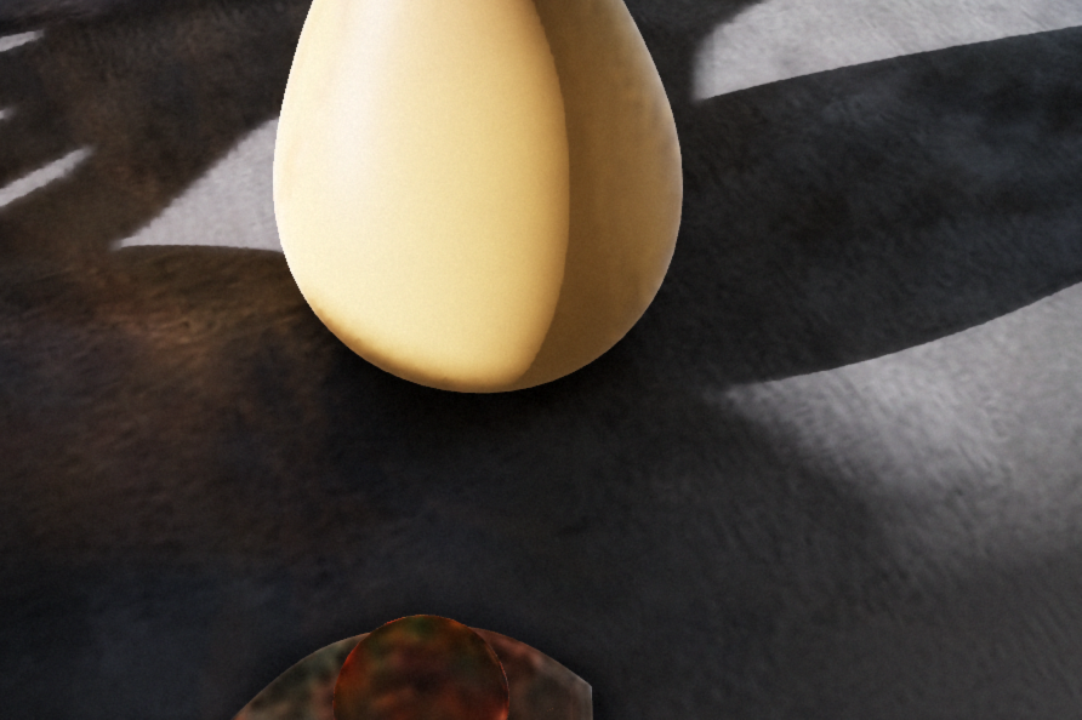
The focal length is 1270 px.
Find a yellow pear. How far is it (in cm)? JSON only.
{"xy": [507, 35], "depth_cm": 20.1}
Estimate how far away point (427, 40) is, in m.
0.201
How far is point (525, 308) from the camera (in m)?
0.208
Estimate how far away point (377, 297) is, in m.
0.212
